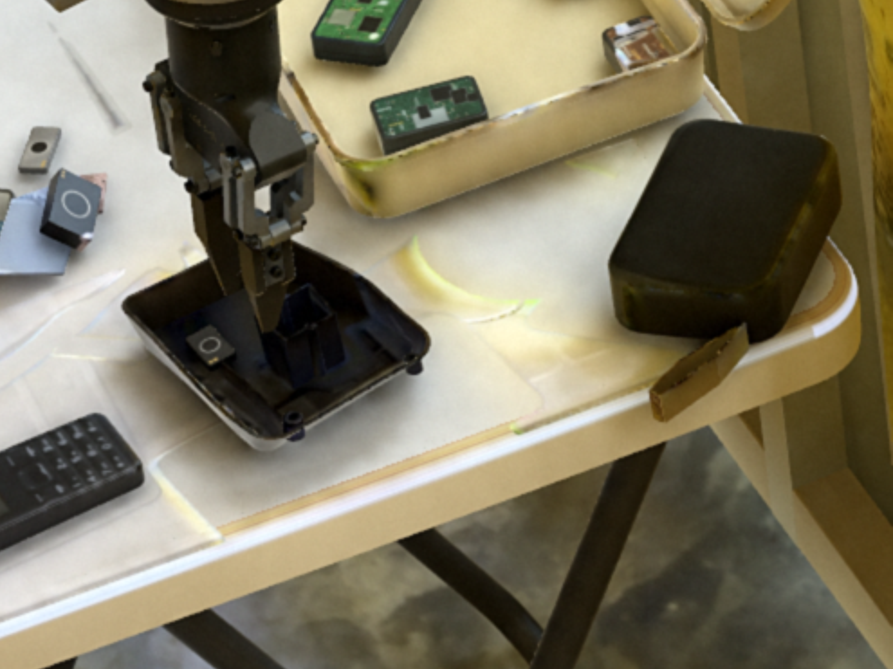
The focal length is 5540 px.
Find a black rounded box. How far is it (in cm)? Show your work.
Position in the image: (697, 228)
Edges: (628, 222), (795, 306)
Span in pixels = sqrt((795 - 628)^2 + (306 - 222)^2) = 187 px
True span ≈ 8.7 cm
Distance from the camera = focal length * true span / span in pixels = 5540 * 8.7 / 187 = 257.7 cm
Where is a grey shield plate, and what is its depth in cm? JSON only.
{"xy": [31, 253], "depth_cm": 268.2}
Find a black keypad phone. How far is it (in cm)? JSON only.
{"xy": [71, 471], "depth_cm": 256.1}
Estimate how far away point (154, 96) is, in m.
2.462
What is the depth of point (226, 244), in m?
2.505
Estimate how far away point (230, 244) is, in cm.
250.7
